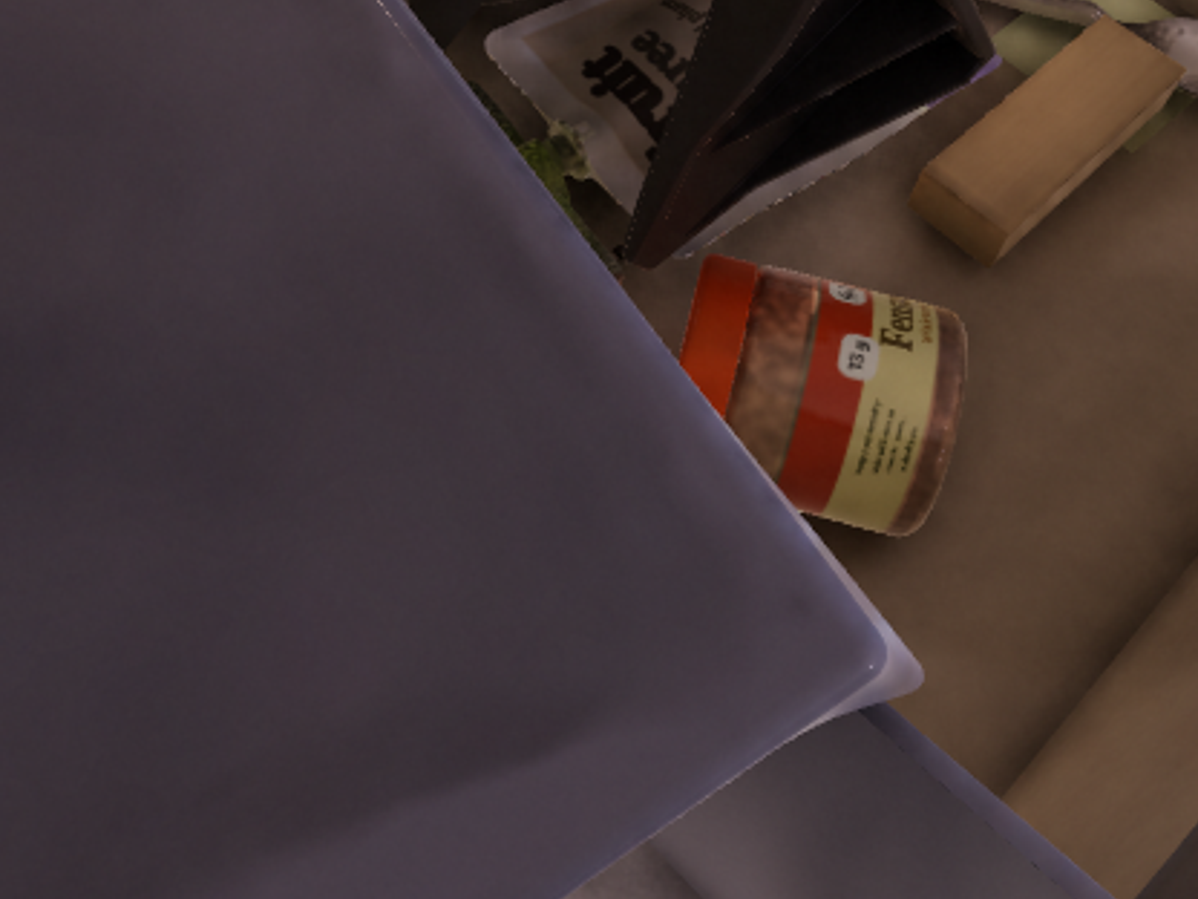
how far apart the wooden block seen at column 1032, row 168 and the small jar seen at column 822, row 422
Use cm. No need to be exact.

11

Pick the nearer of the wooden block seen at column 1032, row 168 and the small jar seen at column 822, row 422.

small jar

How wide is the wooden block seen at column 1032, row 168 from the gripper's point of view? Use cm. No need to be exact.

3

